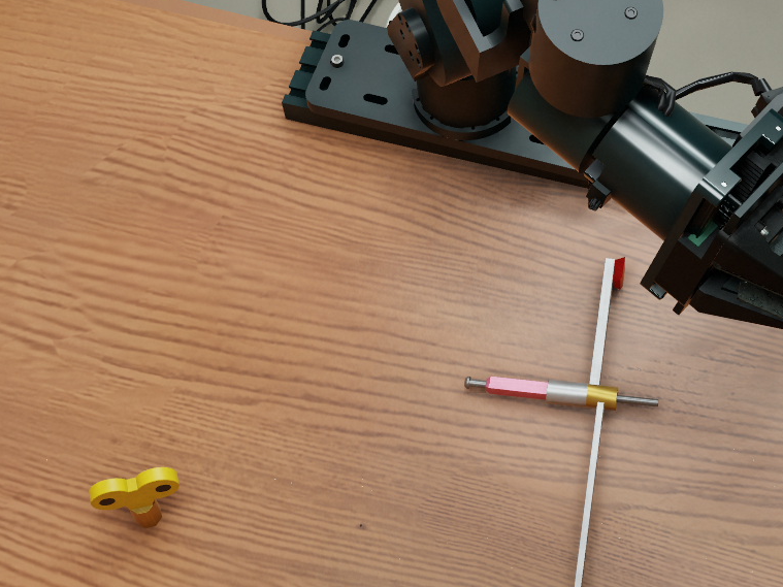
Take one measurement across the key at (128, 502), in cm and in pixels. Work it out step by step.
Actual size ~ 4.1 cm
Endpoints: (103, 509), (174, 492)
Apparent size = sqrt((174 - 103)**2 + (509 - 492)**2) = 73 px
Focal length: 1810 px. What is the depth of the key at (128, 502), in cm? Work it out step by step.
Depth = focal length * actual size / apparent size = 1810 * 4.1 / 73 = 101.7 cm
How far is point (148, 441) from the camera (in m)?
1.074
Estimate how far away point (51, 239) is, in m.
1.148
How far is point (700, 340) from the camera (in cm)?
108.0
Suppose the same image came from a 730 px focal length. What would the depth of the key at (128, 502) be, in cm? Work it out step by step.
Depth = focal length * actual size / apparent size = 730 * 4.1 / 73 = 41.0 cm
